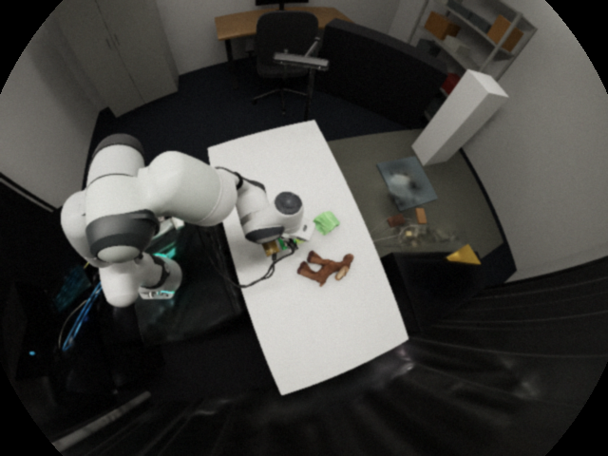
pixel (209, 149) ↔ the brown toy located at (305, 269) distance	2.5 feet
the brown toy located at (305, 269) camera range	3.0 feet
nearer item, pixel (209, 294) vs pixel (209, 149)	pixel (209, 294)
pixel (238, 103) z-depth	7.0 feet
